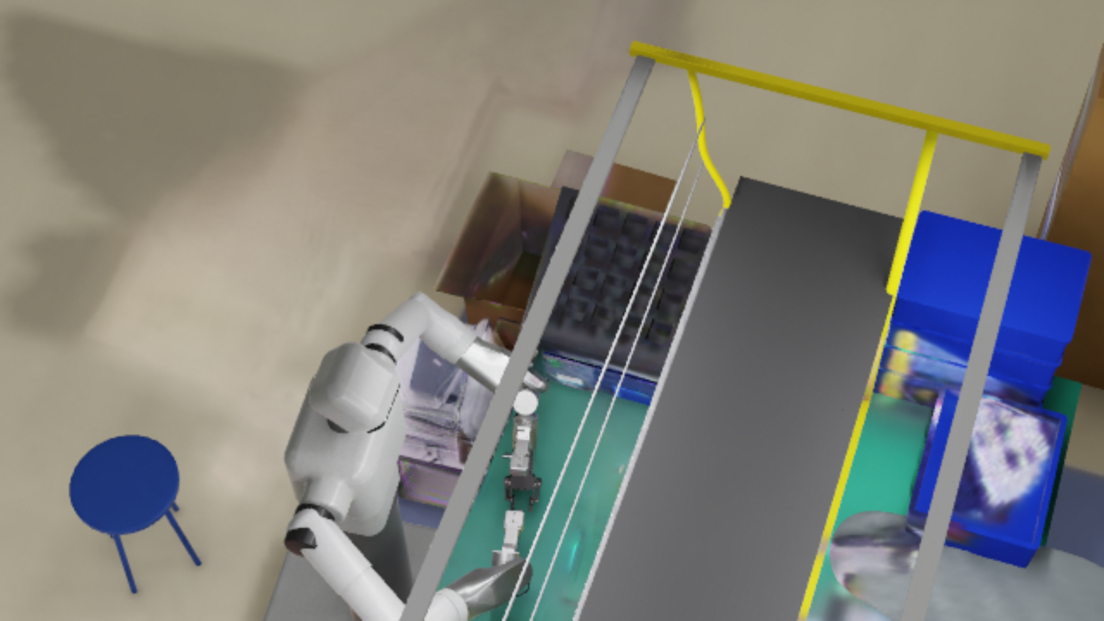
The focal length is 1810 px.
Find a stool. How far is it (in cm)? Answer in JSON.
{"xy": [140, 475], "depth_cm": 463.3}
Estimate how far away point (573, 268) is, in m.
4.49
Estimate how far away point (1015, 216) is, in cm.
362.8
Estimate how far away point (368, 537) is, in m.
4.07
